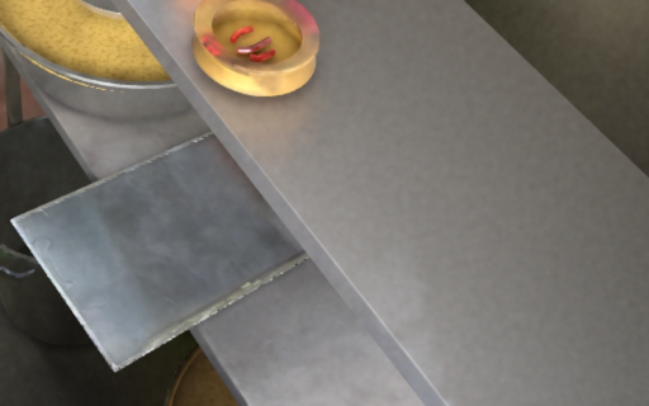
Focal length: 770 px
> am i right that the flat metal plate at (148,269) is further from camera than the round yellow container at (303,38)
yes
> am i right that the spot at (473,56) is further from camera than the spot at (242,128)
yes
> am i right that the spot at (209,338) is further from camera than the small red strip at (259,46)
yes
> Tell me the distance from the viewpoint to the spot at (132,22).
38.0 in
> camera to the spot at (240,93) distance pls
35.7 in
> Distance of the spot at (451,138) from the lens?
37.1 in
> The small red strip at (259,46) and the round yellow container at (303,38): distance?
2.3 in
